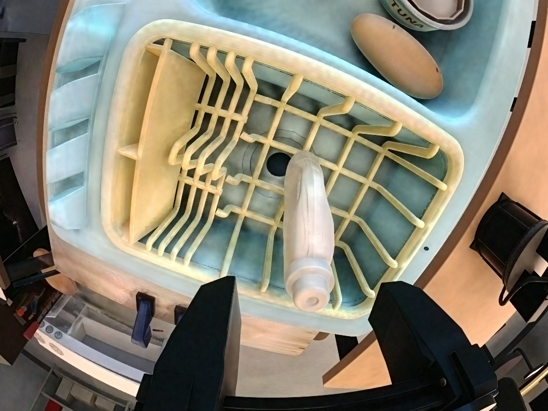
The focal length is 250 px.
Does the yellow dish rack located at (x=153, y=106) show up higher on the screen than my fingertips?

yes

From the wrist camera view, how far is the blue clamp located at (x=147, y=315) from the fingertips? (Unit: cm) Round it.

25 cm

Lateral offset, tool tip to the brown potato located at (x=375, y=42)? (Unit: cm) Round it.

right: 4 cm

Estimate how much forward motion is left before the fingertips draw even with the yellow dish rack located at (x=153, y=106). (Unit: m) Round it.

0.05 m

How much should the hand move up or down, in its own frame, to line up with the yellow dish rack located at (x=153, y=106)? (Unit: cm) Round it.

up: 7 cm

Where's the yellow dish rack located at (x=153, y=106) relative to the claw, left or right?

left

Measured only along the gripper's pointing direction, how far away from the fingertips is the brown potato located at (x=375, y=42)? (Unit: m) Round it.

0.08 m

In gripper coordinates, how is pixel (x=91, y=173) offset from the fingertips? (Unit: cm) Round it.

left: 12 cm / up: 4 cm / forward: 5 cm

